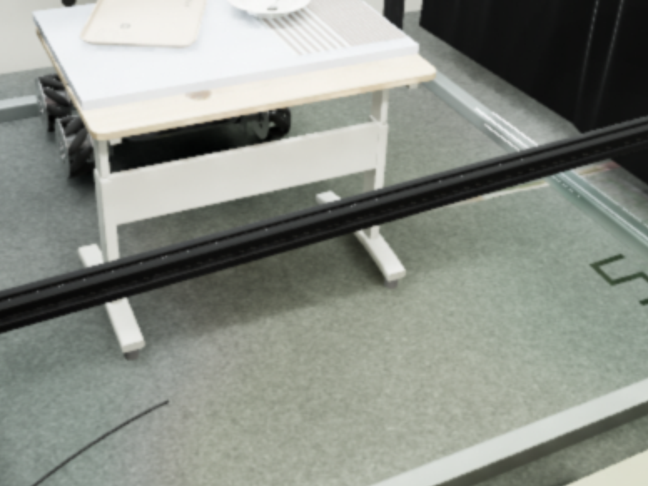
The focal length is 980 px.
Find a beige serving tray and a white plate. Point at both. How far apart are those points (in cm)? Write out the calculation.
Beige serving tray: pixel (174, 10), depth ≈ 243.0 cm
White plate: pixel (288, 0), depth ≈ 248.4 cm
Gap across the image ≈ 28.0 cm
Depth gap = 248.4 - 243.0 = 5.4 cm
Total distance = sqrt(gap across the image^2 + depth gap^2) = sqrt(28.0^2 + 5.4^2) = 28.5 cm
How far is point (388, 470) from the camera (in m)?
2.09
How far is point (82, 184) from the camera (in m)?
2.97
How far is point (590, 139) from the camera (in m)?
1.67
